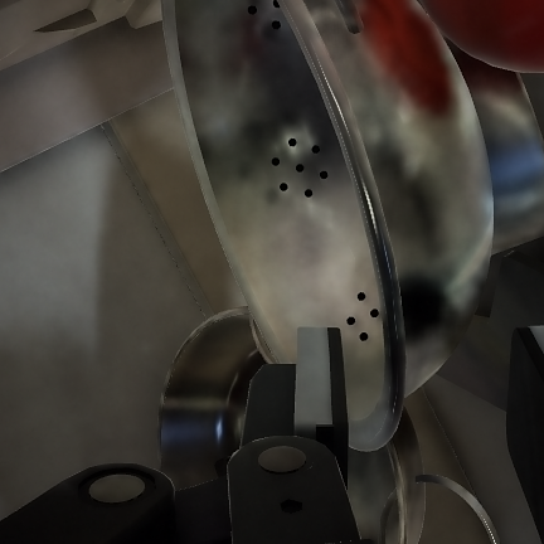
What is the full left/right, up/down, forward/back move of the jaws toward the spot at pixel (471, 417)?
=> Right by 0.028 m, down by 0.077 m, forward by 0.135 m.
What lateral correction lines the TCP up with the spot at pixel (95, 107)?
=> Left by 0.088 m.
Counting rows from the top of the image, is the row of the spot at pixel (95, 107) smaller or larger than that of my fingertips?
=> Smaller.
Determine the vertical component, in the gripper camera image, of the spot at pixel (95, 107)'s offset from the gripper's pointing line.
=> Up by 0.023 m.
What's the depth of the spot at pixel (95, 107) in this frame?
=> About 0.272 m.
